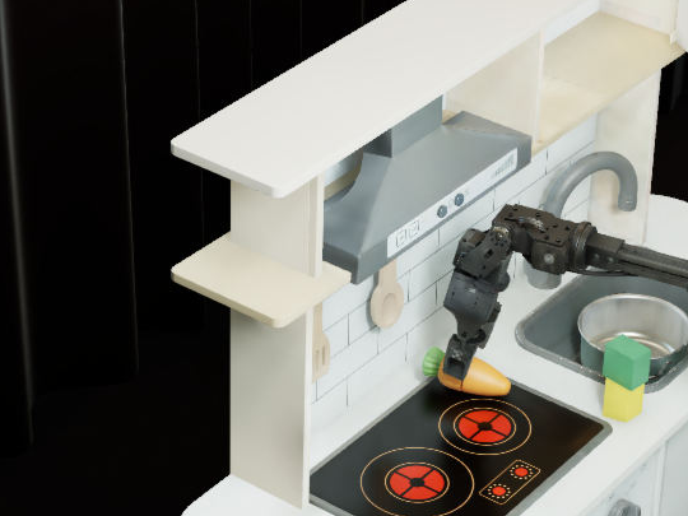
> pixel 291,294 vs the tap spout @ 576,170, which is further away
The tap spout @ 576,170 is more distant.
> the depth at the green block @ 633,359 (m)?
It's roughly 2.30 meters from the lens.
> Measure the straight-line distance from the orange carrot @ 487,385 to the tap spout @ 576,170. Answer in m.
0.28 meters
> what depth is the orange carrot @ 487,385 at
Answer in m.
2.35 meters, roughly.
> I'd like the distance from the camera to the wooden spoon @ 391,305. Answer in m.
2.32 meters or so.
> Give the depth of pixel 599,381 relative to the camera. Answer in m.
Roughly 2.40 meters from the viewpoint.
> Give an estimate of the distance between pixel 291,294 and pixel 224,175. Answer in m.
Best guess: 0.14 meters.
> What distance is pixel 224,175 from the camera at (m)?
1.97 meters, roughly.
